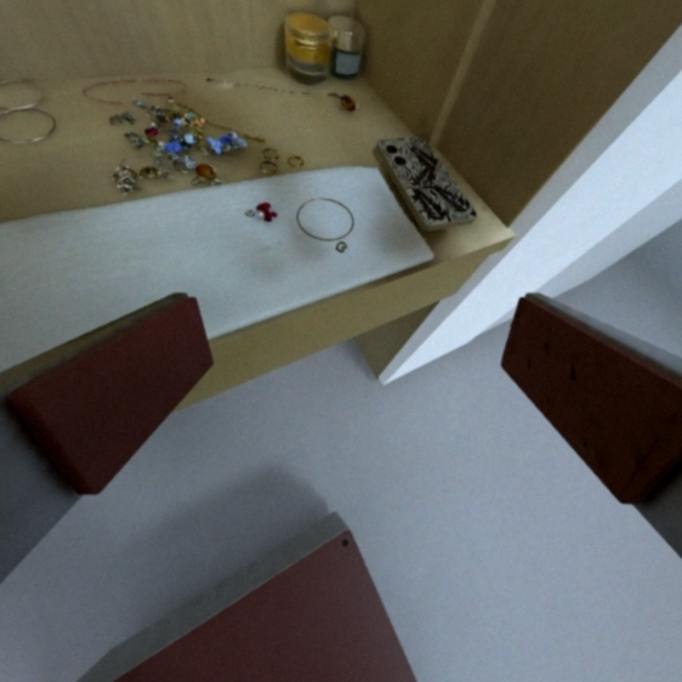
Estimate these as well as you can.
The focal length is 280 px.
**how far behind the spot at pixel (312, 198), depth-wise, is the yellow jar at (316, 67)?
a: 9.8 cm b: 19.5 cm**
a: 9.8 cm

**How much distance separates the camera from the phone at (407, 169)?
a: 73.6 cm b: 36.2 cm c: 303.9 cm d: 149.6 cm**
b: 36.2 cm

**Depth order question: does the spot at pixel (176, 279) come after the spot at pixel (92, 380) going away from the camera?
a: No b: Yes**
b: Yes

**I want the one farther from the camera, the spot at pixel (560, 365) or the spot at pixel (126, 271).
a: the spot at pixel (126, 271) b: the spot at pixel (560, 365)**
a: the spot at pixel (126, 271)

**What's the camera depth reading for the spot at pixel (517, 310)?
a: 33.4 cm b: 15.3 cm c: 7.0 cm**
c: 7.0 cm

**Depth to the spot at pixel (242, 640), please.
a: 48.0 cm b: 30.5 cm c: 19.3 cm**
a: 48.0 cm

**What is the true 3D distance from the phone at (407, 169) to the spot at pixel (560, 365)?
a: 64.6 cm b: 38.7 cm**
b: 38.7 cm

